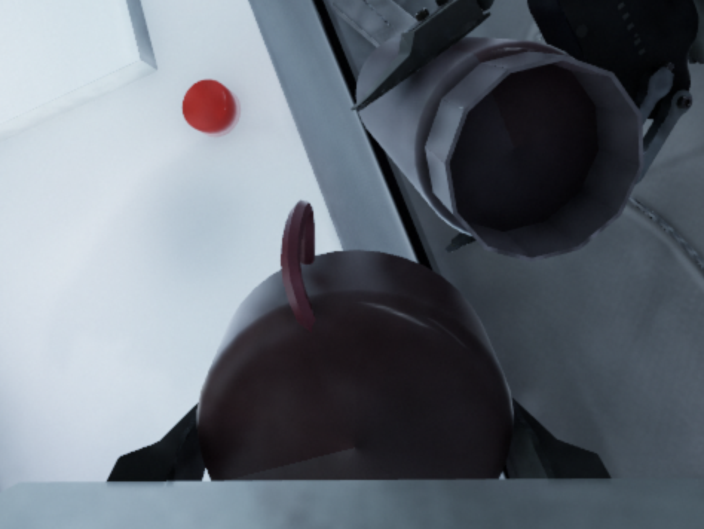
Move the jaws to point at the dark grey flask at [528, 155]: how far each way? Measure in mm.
61 mm to the right; 48 mm up

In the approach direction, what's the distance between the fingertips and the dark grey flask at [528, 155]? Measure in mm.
71 mm

